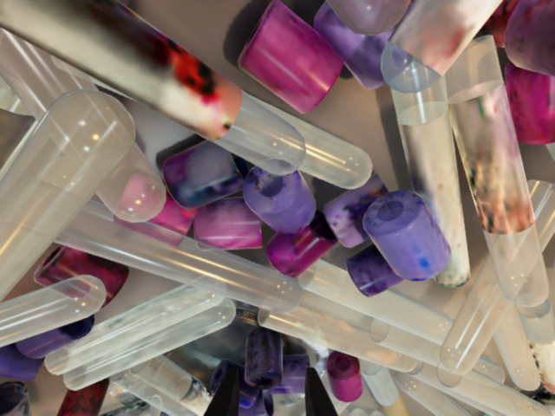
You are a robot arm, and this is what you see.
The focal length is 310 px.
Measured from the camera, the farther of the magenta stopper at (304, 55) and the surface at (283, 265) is the surface at (283, 265).
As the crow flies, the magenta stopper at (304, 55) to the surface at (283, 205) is 3 cm.
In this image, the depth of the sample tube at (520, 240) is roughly 8 cm.
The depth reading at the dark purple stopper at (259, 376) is 12 cm.
